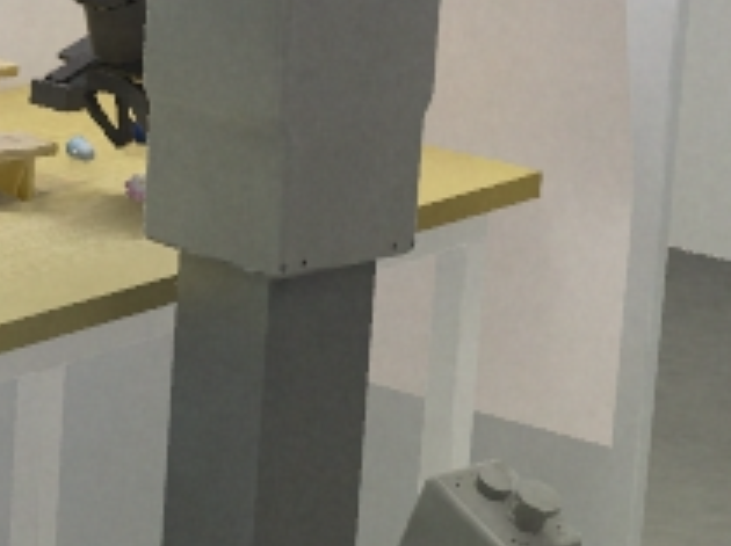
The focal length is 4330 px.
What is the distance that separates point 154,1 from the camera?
11.189 feet

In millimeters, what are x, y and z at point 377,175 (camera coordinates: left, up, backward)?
(-10, 77, -3435)

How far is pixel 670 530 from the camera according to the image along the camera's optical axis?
5448 millimetres

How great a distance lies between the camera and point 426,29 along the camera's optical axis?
3.44 m

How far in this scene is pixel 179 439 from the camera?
350.7cm

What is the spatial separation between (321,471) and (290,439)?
0.05 meters

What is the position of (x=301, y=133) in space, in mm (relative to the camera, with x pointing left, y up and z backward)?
(50, 108, -3358)

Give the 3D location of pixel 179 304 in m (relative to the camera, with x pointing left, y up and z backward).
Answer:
(0.150, -0.025, -3.485)

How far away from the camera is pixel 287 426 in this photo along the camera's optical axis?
135.78 inches

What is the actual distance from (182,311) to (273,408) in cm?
11.6

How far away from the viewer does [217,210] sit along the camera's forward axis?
11.183 feet

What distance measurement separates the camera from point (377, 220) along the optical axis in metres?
3.45

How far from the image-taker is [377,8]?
339.1 cm

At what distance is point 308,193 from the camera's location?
11.087 ft
